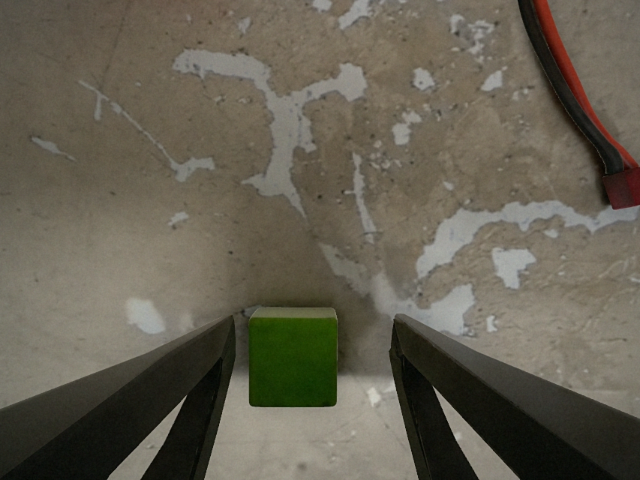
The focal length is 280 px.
Estimate depth: the green block at 310,380. Give it in millimeters.
93 millimeters.
distance camera the spot at pixel 403,355
Give it in millimeters.
82 millimeters.
What is the distance between the camera and the spot at pixel 401,95? Give it in millimeters.
107 millimeters.
Guess how far the spot at pixel 195,70 is from the lens. Give it in millimeters.
106 millimeters.
